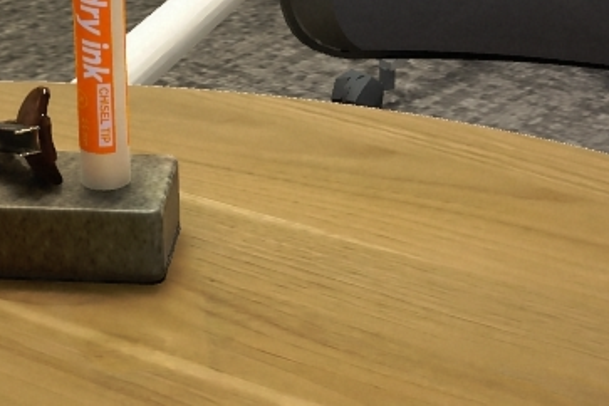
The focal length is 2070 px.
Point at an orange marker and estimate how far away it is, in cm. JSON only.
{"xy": [93, 20], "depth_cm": 70.6}
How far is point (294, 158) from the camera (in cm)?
82.0
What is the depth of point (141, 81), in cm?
102.8
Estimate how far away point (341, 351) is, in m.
0.671
